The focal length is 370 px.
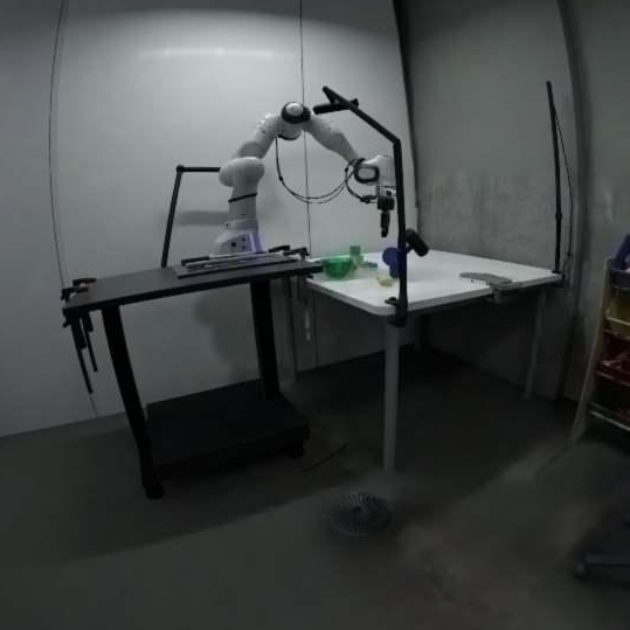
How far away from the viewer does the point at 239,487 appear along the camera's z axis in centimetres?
137.7

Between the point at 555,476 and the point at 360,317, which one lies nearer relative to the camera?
the point at 555,476

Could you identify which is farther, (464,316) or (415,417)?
(464,316)

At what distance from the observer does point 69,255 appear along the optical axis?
1.680m

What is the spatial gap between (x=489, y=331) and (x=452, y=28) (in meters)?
2.086

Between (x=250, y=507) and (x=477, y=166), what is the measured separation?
2213 millimetres

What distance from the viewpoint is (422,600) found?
2.663ft

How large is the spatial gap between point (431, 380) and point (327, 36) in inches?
92.70

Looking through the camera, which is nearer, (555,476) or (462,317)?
(555,476)

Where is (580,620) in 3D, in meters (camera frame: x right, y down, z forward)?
(0.739, 0.871, 0.583)

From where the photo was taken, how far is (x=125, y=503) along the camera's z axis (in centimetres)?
125.7

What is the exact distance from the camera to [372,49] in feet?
6.851

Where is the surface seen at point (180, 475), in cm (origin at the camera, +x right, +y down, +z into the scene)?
(-53.0, 61.4, 127.1)

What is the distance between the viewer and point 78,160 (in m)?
1.578

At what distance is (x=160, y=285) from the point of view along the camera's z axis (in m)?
1.133

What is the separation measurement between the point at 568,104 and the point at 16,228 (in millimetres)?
2947

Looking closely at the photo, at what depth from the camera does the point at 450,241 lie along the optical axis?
235.9 cm
